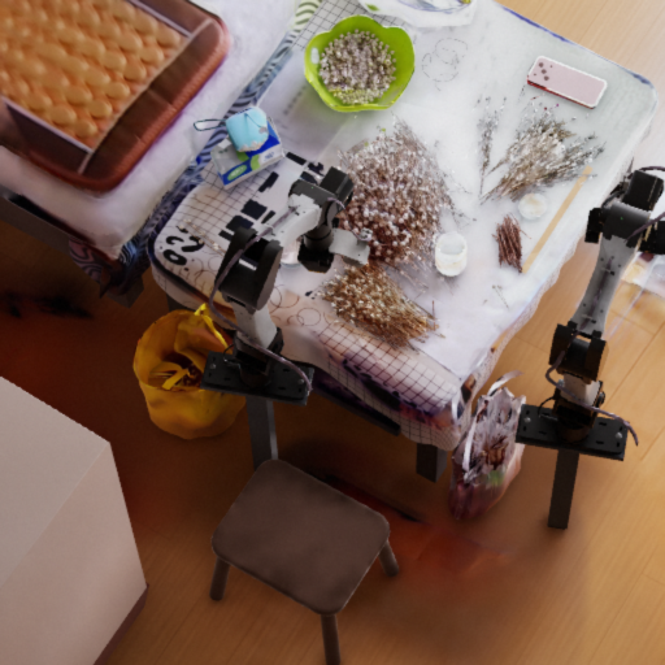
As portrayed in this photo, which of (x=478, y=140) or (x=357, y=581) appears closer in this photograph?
(x=357, y=581)

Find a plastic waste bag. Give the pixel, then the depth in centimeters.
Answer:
(479, 485), 454.4 centimeters

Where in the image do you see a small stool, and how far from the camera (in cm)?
(281, 552), 438.7 cm

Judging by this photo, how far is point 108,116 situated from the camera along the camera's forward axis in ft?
15.26

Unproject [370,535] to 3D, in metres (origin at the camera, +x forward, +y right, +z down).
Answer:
(4.401, 0.075, 0.398)

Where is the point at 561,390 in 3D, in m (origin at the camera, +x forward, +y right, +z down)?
(4.075, 0.416, 0.105)

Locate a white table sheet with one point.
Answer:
[482,272]

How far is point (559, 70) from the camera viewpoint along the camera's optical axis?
471.2 centimetres

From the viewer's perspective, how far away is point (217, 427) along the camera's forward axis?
473.9 cm

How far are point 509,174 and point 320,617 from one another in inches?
38.61

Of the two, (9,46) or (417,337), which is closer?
(417,337)

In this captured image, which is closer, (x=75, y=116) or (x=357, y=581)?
(x=357, y=581)

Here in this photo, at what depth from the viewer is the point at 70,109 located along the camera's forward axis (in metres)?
4.67

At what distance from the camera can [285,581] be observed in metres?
4.36

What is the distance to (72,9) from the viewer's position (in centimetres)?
478.2

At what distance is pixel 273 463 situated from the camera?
4.48 meters

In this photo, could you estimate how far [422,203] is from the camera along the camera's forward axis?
451.3cm

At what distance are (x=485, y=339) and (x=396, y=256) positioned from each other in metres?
0.24

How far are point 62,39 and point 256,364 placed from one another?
91.7cm

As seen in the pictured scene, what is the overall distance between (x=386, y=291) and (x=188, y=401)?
46.4cm
